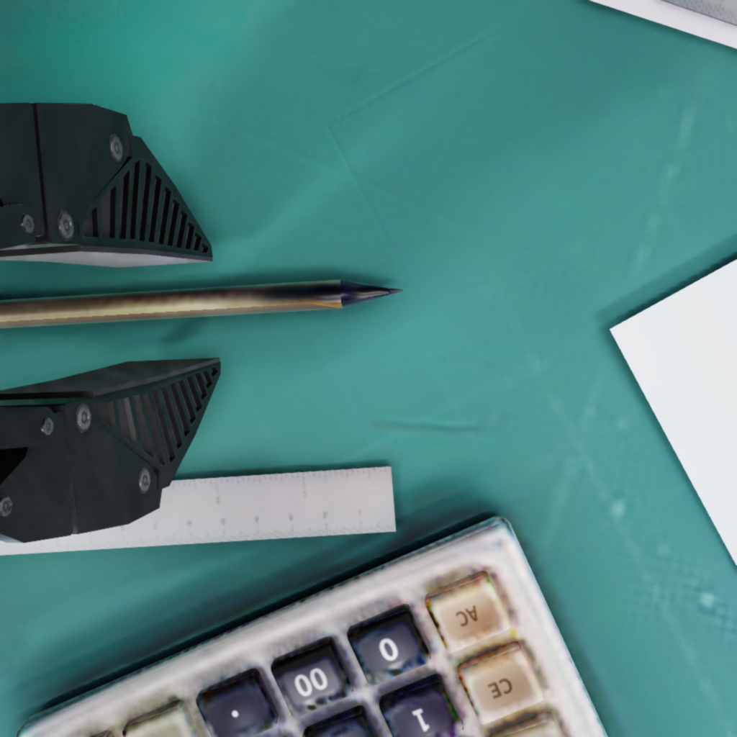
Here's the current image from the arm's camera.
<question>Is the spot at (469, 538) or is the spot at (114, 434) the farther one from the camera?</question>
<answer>spot at (469, 538)</answer>
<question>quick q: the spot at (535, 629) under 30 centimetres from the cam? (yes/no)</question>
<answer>yes</answer>
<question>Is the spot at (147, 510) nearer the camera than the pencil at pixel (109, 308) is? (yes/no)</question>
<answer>yes</answer>
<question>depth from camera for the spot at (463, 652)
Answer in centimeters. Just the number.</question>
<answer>21.5</answer>
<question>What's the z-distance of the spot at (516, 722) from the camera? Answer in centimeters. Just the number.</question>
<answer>21.4</answer>
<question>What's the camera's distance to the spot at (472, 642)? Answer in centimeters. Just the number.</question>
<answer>21.0</answer>
